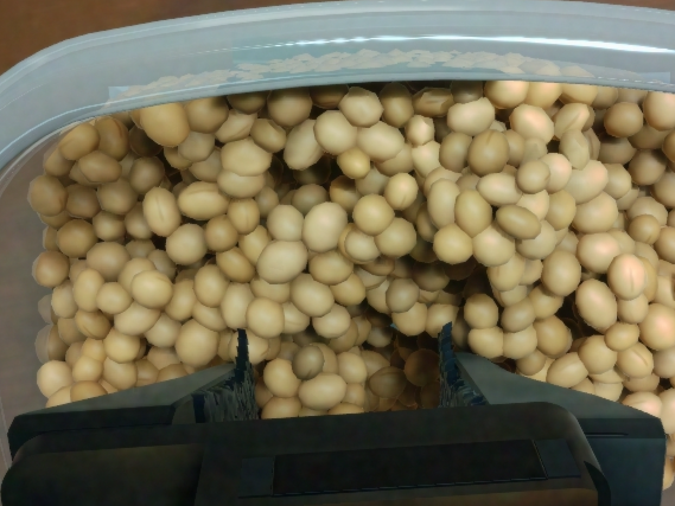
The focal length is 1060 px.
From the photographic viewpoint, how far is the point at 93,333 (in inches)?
7.75

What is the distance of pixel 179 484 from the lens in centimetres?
12.8

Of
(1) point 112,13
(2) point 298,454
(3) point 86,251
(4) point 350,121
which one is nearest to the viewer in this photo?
(2) point 298,454

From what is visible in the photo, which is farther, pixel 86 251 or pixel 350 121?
pixel 86 251

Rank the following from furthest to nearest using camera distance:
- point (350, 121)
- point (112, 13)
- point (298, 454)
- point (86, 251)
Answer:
1. point (112, 13)
2. point (86, 251)
3. point (350, 121)
4. point (298, 454)

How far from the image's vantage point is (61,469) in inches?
4.99

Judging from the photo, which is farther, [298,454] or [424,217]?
[424,217]

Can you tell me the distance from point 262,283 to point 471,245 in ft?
0.135

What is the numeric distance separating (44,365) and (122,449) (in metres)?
0.083

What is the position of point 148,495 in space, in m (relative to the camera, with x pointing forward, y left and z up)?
(0.128, 0.023, -0.029)

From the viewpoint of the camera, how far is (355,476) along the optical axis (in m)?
0.116

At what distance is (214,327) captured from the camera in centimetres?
19.6

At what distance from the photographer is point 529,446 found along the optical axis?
0.393ft

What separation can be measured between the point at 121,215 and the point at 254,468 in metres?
0.092

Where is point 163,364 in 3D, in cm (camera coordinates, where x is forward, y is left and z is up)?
(20.6, 3.4, -2.2)

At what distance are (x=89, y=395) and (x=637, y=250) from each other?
4.09 inches

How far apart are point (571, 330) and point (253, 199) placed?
66 mm

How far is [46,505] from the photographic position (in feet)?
0.421

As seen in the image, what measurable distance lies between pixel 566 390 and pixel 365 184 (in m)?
0.054

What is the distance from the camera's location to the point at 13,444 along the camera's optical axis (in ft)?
0.434

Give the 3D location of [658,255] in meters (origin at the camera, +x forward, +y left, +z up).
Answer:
(0.195, -0.059, 0.000)

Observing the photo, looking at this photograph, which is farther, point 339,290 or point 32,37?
point 32,37

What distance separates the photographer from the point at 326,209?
0.608ft
